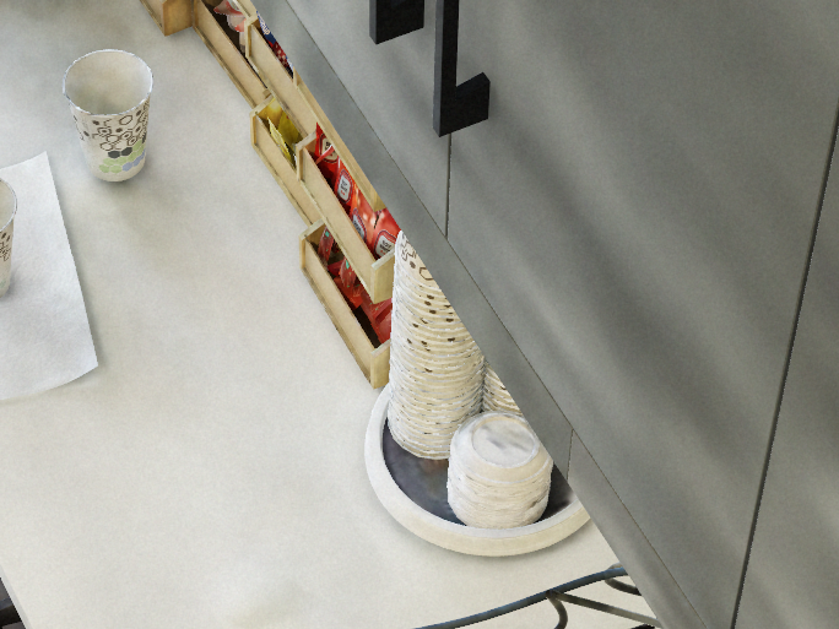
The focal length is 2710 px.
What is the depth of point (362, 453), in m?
2.520
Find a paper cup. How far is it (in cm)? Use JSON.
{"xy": [111, 142], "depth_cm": 264.9}
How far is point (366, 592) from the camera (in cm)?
242.9
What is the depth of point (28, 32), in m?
2.827
